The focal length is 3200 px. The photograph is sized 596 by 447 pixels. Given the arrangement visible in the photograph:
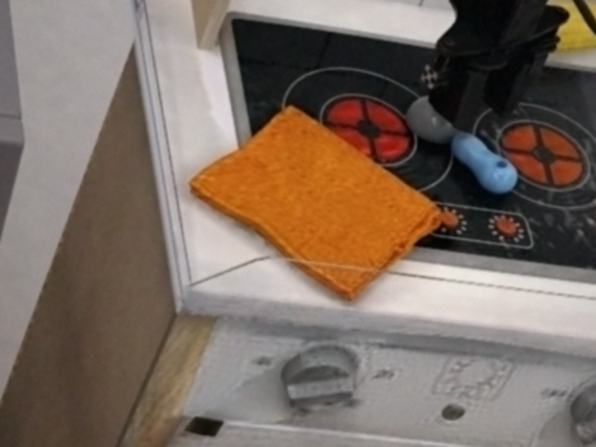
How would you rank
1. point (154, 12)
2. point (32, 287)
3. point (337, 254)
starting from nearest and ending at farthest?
point (337, 254) → point (154, 12) → point (32, 287)

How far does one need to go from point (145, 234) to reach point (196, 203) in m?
0.12

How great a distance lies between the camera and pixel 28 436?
2.13 meters

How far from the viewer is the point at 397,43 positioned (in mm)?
1957

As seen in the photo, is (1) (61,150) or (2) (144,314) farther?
(1) (61,150)

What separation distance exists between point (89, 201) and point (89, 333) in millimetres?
93

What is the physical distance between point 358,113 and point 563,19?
0.14m

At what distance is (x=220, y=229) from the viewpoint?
1.79m

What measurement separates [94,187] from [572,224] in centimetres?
33.2

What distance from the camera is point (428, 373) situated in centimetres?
184.2

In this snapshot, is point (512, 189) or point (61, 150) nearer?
point (512, 189)

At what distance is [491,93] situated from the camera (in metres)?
1.87

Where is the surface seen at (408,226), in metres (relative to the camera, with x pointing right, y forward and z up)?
(0.063, 1.822, -0.002)

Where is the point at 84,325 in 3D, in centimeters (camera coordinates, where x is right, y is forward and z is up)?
(-13.5, 202.4, -6.5)

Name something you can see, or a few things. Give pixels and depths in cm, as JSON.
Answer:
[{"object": "blue-handled toy", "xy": [492, 172], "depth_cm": 187.0}, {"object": "orange cloth", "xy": [339, 191], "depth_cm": 182.7}]

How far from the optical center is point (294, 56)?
1.92m

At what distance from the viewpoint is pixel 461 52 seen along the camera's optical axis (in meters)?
1.79

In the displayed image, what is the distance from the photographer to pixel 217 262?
1.77 meters
